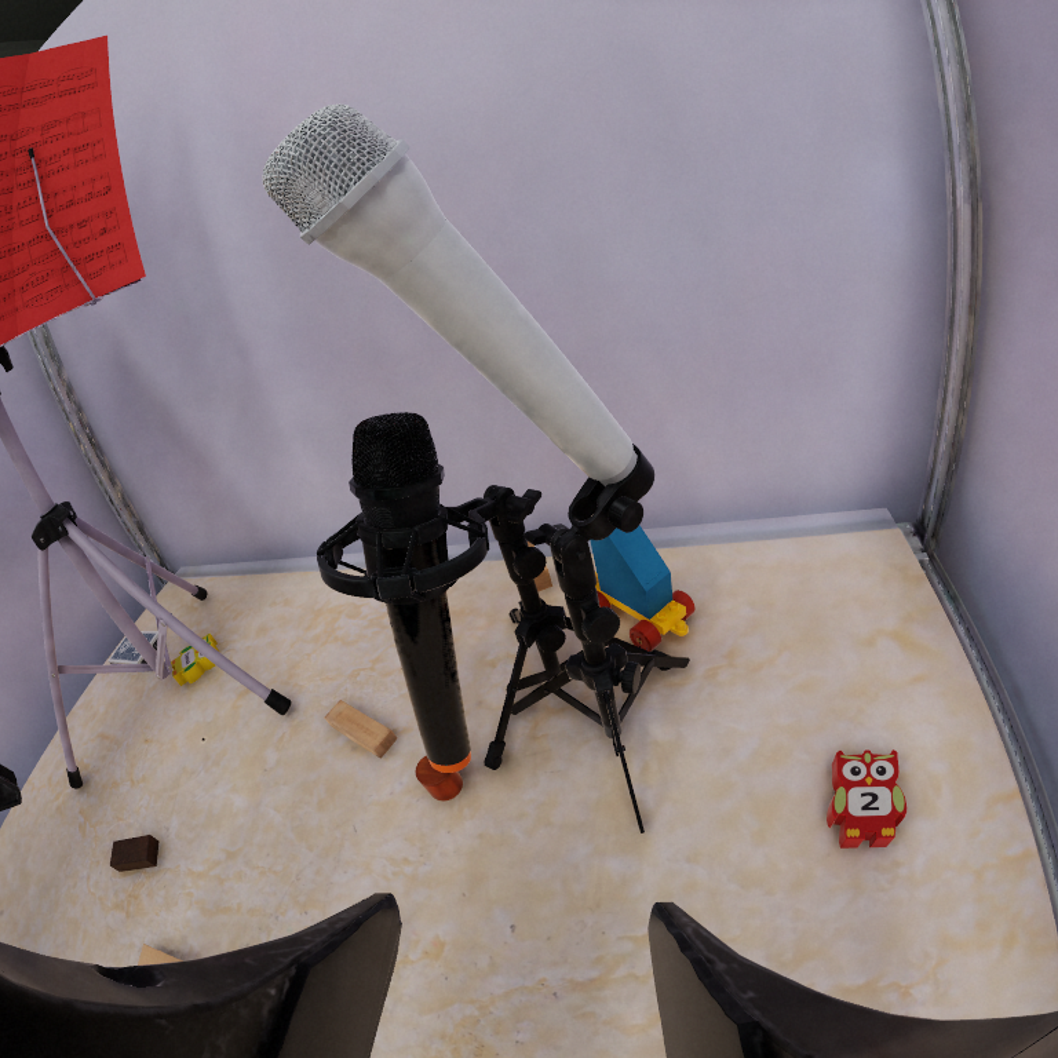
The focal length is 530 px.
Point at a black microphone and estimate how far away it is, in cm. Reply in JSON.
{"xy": [429, 639], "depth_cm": 29.3}
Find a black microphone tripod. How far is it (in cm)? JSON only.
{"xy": [506, 521], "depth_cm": 34.5}
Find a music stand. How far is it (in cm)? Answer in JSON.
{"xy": [53, 529], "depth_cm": 36.8}
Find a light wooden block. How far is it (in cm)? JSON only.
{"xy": [338, 718], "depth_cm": 44.6}
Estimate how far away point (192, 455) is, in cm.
63.7
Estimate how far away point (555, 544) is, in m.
0.29
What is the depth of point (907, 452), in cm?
50.7
